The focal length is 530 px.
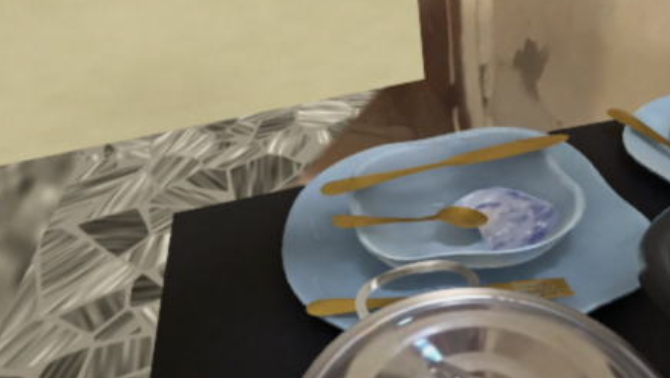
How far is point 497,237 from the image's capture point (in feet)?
1.241

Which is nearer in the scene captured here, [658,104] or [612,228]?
[612,228]

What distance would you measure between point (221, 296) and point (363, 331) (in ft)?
0.544

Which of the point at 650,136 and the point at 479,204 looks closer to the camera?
the point at 479,204

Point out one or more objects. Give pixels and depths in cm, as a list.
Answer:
- gold fork (549,283): 35.0 cm
- steel pot (473,283): 30.9 cm
- gold knife (484,153): 43.0 cm

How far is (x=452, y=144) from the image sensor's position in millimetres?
461

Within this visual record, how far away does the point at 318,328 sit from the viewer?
14.59 inches

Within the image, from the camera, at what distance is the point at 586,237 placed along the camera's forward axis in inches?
15.37

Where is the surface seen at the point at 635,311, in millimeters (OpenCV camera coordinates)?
(196, 80, 334)

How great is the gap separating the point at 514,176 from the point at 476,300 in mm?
190

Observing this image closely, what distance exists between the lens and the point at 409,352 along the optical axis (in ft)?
0.854

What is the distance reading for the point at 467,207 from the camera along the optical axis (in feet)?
1.397

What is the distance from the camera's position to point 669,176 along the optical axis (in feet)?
1.373

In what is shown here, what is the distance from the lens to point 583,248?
382mm

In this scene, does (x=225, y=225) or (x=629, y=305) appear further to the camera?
(x=225, y=225)

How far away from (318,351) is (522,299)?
0.141 metres

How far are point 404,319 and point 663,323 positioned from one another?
176 millimetres

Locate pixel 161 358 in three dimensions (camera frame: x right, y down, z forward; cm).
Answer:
(-11.6, 11.5, 37.3)
